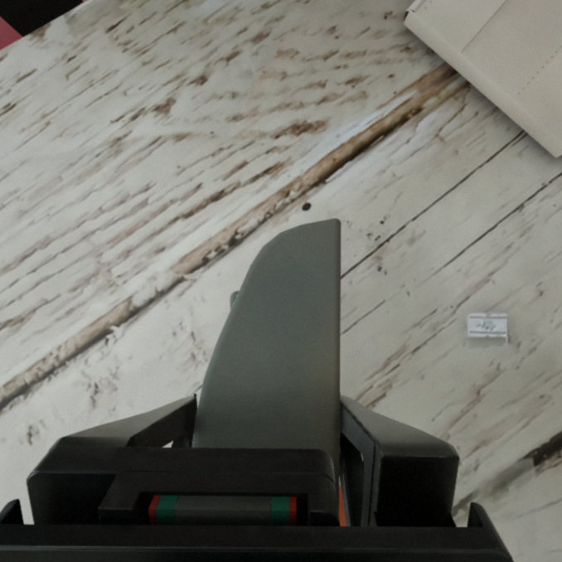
Input: From the camera, how far is the beige zip wallet at (549,26)?
Output: 24.5 centimetres
Input: Please determine how far apart the beige zip wallet at (549,26) and the small white label at (490,320) are.
Output: 15.3 centimetres
Input: Find the real distance, not the image one, between the surface at (545,97) and the surface at (520,8).
Output: 4.6 centimetres
Input: What's the front-to-back distance from the surface at (159,555) to the surface at (240,309), relative to the camera?
Output: 8.2 centimetres
Input: Estimate depth: the surface at (545,97).
Output: 24.8 centimetres
